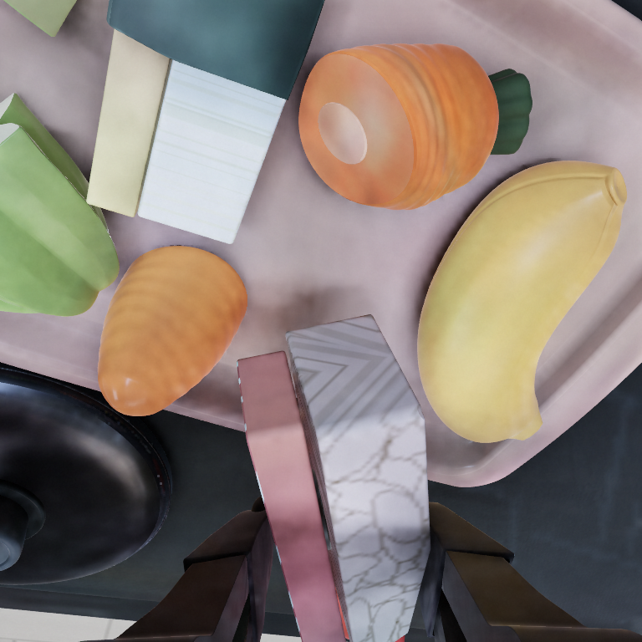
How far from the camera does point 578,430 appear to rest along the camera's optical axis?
0.780 ft

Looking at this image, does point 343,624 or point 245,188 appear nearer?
point 245,188

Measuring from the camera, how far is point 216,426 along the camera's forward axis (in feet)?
0.73

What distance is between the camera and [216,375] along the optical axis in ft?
0.66

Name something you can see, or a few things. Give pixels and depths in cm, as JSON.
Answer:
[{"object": "orange toy carrot", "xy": [456, 118], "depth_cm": 12.7}, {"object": "toy omelette sushi", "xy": [187, 63], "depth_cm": 10.8}, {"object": "yellow banana toy", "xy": [468, 323], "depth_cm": 15.9}]

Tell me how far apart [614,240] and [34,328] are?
0.511 ft

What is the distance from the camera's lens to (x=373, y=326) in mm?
137

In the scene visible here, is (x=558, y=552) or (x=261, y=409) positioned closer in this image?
(x=261, y=409)

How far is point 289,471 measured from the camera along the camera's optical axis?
0.395ft

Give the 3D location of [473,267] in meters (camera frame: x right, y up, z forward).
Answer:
(0.037, 0.013, 0.156)

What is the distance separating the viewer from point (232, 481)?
9.44 inches

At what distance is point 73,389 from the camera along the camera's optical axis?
7.77 inches

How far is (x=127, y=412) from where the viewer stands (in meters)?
0.16

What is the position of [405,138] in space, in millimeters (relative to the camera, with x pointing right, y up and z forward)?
(16, 35, 125)

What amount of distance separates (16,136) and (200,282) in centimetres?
5.8

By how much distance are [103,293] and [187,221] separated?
0.06 m

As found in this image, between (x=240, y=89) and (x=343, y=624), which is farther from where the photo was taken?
(x=343, y=624)

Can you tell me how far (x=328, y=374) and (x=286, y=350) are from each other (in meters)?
0.08
